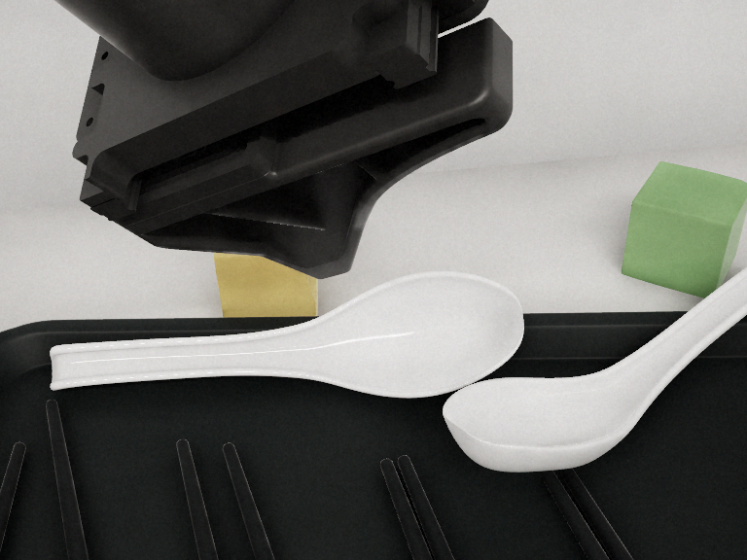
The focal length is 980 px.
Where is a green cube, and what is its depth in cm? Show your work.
Position in the image: (665, 243)
Edge pixels: (669, 288), (699, 169)
Span in pixels = √((699 − 669)² + (288 − 169)²) = 123 px
Real span ≈ 4.6 cm
Distance = focal length × real span ÷ span in pixels = 980 × 4.6 ÷ 123 = 36.7 cm
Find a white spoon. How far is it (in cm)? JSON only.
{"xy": [445, 317], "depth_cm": 32.5}
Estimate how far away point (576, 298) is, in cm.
36.2
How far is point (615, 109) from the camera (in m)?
0.42
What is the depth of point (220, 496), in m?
0.30
